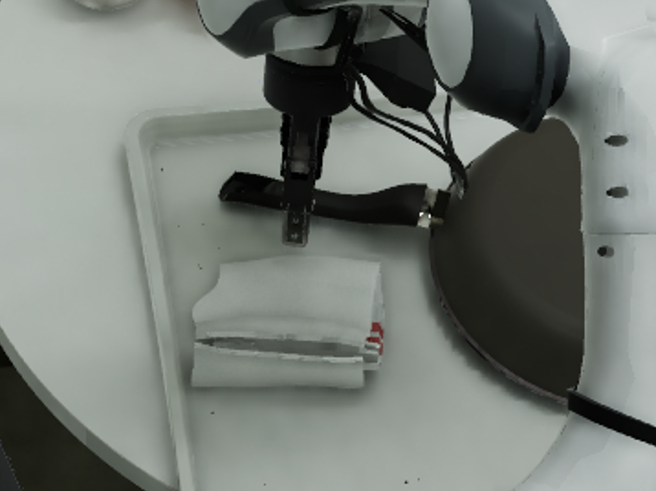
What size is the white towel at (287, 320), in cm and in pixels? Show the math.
Real size ≈ 16.1 cm
Edge pixels: (192, 319), (384, 322)
Size in the image = √((384 - 192)² + (322 - 319)²) = 192 px
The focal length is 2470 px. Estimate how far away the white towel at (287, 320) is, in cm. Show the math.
Distance from the camera = focal length × real size / size in the image = 2470 × 16.1 / 192 = 207.1 cm
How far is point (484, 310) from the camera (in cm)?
204.1
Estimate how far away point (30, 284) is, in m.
2.113
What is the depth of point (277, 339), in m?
2.036
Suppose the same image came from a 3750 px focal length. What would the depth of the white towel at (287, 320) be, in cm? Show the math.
Distance from the camera = focal length × real size / size in the image = 3750 × 16.1 / 192 = 314.5 cm
